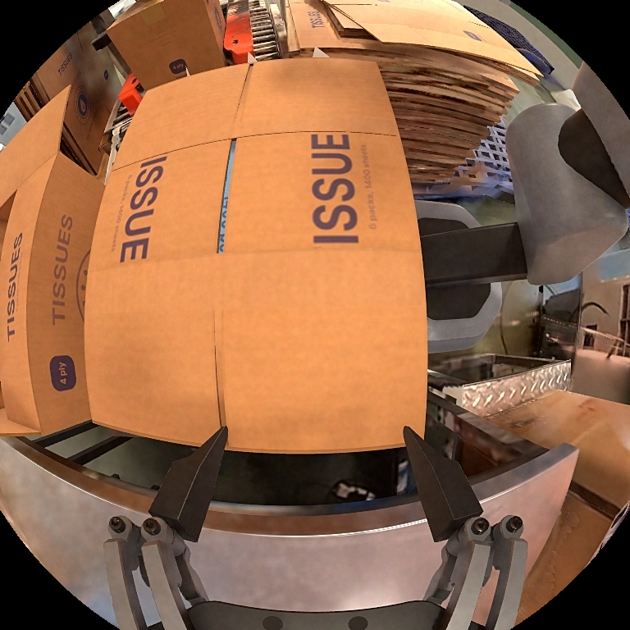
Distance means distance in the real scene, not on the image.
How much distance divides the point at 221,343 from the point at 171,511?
4.09 inches

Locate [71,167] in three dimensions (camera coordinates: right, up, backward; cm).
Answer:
(-34.1, 20.6, -19.6)

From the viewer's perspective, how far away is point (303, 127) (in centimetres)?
15.9

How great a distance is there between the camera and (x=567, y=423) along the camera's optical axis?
0.973ft

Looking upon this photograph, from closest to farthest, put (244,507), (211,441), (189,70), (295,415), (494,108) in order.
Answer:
1. (211,441)
2. (295,415)
3. (244,507)
4. (494,108)
5. (189,70)

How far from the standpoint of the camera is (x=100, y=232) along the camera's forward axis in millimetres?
155

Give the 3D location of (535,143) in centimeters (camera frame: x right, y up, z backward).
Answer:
(25.1, 19.6, -16.4)

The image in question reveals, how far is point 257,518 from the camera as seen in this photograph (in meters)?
0.171

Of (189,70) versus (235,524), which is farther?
(189,70)

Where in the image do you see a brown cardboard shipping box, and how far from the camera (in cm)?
[204, 342], 14.9 cm

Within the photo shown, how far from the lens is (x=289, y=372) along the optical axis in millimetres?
148

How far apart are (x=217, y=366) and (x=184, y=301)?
47mm

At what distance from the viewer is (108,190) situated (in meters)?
0.157

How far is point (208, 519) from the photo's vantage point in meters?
0.161

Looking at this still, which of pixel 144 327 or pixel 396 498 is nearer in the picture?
pixel 144 327

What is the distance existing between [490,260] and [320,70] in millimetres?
537

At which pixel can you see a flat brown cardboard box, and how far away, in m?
(395,37), 0.271 m

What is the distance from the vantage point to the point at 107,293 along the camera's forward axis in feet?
0.494

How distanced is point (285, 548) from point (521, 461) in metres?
0.277
